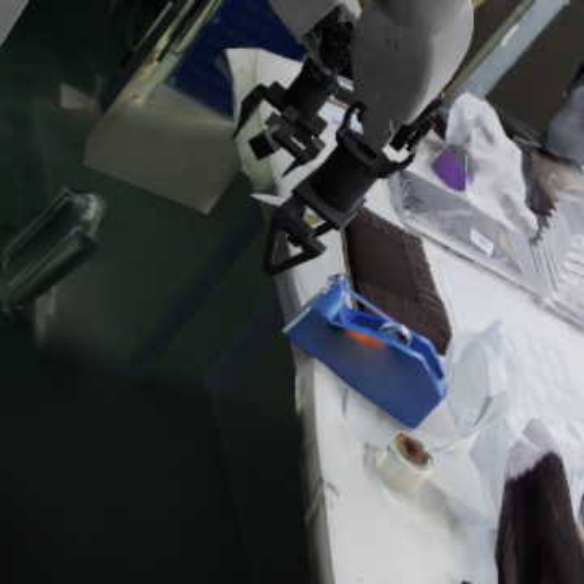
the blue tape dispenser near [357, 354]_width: 11 cm
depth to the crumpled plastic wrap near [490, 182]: 247 cm
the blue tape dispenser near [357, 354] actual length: 22 cm
